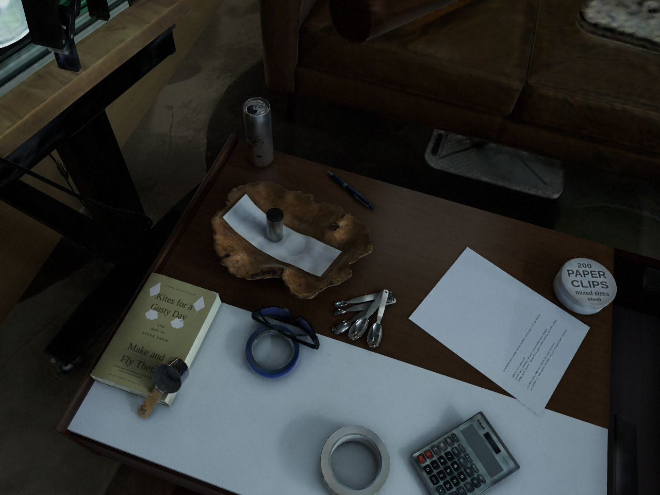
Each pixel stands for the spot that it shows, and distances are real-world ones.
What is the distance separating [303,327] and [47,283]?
2.887ft

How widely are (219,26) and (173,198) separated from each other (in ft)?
2.94

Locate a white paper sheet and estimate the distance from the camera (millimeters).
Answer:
(497,310), 1001 millimeters

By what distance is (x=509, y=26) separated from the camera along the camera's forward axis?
1509mm

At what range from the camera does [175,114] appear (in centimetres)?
182.2

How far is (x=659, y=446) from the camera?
3.463ft

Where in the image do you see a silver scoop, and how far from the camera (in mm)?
[170, 377], 861 mm

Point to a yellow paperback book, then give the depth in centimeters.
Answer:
(162, 334), 90.4 centimeters

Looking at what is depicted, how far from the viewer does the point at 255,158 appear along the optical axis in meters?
1.14

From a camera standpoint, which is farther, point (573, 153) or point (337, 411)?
point (573, 153)

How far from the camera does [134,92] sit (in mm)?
1876

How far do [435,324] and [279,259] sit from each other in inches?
12.89

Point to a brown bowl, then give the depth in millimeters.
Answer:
(340,227), 1039 millimeters

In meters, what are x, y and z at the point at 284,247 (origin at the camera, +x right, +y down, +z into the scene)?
(-0.091, 0.001, 1.041)

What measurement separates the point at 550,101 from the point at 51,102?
3.957 feet

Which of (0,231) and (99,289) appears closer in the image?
(99,289)

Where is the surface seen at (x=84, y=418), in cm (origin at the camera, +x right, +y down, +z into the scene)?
(-40.6, 28.3, 85.4)

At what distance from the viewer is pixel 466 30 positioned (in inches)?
58.35

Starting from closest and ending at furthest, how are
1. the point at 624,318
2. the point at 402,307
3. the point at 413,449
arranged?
the point at 413,449
the point at 402,307
the point at 624,318

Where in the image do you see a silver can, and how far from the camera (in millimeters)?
(256, 139), 1090 millimeters

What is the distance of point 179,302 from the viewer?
3.078ft

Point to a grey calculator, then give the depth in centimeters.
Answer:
(475, 456), 83.7 centimeters

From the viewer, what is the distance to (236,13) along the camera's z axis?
2.16 meters
